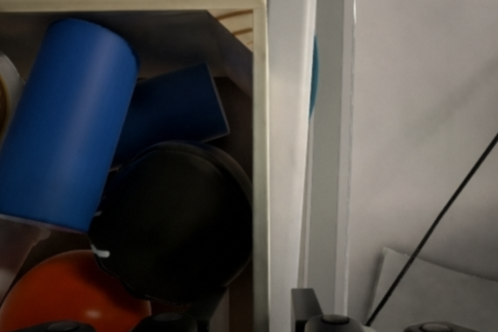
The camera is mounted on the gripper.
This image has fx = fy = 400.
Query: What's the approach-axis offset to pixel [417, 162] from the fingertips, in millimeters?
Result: 173 millimeters
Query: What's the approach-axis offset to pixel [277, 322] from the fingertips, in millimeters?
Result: 44 millimeters
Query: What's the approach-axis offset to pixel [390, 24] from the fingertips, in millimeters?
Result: 169 millimeters
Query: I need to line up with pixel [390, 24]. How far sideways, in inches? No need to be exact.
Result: 4 inches right
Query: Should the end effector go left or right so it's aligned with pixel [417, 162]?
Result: right
